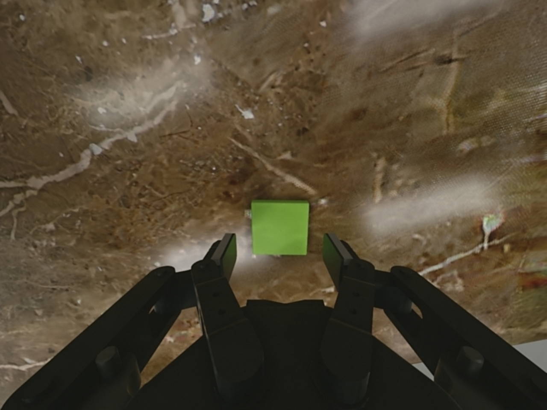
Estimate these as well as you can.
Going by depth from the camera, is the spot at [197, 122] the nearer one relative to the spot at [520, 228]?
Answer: yes
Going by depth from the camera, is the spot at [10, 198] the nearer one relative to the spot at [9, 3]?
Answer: no
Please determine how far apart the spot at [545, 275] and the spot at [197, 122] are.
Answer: 35.2 cm
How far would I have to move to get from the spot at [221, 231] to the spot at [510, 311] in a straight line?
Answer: 30.7 cm
